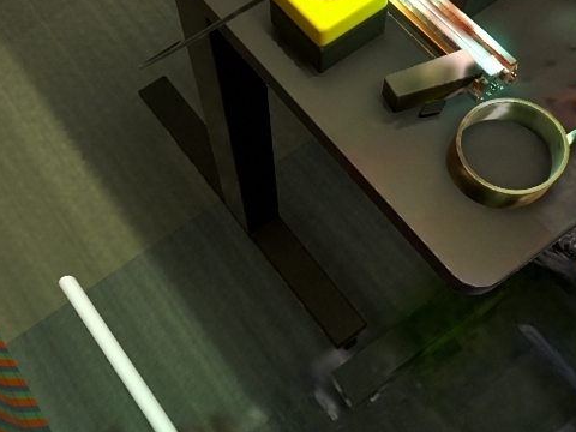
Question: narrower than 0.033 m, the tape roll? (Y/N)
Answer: N

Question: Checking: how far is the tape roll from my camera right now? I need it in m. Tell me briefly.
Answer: I'd say 0.559 m.

